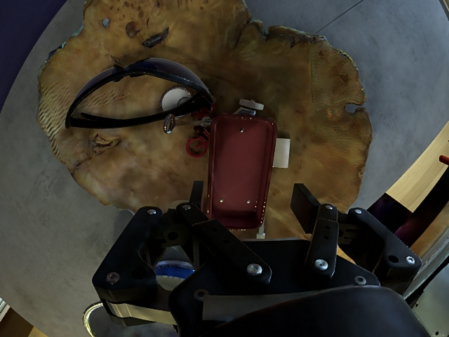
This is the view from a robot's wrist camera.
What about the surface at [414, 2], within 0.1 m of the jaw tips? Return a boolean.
false

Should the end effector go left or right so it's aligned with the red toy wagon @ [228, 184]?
left

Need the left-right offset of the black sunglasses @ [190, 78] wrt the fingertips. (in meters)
left: 0.043 m

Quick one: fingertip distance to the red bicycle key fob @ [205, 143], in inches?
2.5 in

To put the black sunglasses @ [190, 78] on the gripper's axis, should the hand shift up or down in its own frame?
up

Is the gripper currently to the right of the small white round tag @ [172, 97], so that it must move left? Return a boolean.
true

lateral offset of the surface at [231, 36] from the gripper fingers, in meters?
left: 0.012 m

